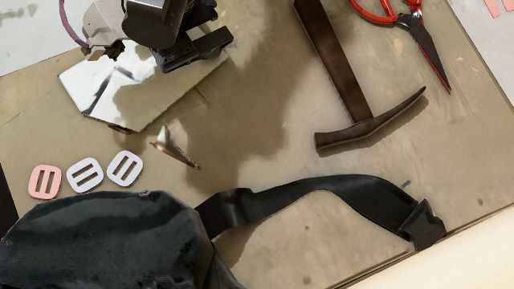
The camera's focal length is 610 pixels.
Side to side, the width of the buckle seen at (82, 189) is about 4 centimeters.
